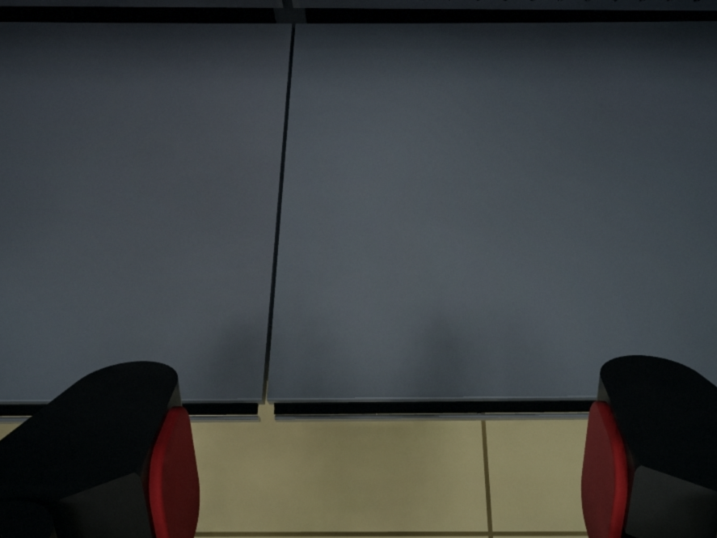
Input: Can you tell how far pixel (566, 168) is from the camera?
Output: About 506mm.
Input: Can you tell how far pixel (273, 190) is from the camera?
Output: About 507mm.
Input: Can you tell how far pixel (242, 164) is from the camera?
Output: About 519mm.
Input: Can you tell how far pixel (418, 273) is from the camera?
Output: About 470mm.
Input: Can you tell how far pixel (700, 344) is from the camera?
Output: About 437mm.
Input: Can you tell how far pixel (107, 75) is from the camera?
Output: About 565mm.
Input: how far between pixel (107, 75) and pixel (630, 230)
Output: About 456mm.
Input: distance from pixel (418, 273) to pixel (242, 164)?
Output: About 170mm.
